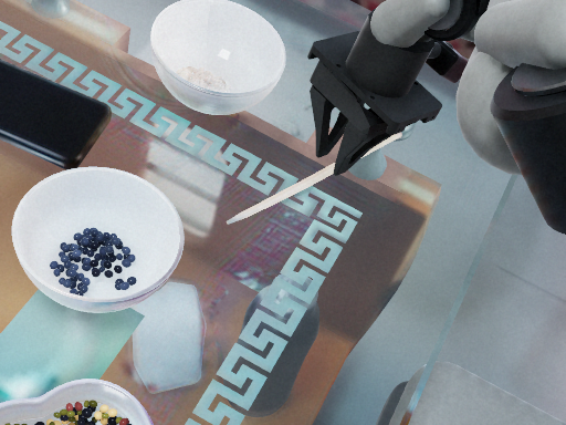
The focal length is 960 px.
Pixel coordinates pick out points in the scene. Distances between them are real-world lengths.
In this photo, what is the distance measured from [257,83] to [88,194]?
0.214 m

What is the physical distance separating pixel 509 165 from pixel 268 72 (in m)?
0.440

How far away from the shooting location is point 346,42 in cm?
79.3

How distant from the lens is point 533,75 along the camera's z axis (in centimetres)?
39.3

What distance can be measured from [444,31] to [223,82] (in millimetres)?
253

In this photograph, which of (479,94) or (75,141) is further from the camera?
(75,141)

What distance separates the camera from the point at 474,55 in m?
0.470

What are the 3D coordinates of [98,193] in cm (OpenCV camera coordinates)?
(-14.1, -1.5, 73.3)

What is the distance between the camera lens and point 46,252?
2.344 feet

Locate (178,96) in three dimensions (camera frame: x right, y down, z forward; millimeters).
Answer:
(-89, -99, 821)

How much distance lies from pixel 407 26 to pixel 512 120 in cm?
33.0

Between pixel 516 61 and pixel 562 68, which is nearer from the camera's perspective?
pixel 562 68

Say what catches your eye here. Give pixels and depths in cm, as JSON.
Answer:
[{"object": "wooden chopstick", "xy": [291, 189], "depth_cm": 82.4}, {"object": "black beans", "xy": [71, 271], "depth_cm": 70.1}, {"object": "white bowl", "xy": [181, 44], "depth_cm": 87.9}, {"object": "black phone", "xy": [66, 141], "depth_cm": 79.0}]

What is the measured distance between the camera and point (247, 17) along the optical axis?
0.879 m

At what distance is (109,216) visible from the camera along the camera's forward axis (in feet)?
2.430

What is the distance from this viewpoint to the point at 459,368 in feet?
3.512

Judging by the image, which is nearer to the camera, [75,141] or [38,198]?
[38,198]

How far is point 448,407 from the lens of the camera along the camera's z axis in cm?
102.4
